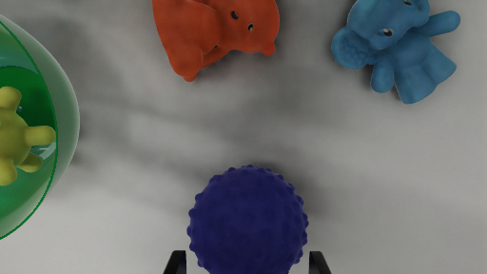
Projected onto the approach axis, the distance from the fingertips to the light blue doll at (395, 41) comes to 53 millimetres.
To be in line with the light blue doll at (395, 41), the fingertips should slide 103 millimetres to the right.
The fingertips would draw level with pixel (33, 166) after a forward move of 56 millimetres.
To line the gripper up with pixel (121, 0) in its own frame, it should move 93 millimetres to the left and 163 millimetres up.
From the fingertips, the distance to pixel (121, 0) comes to 202 millimetres.
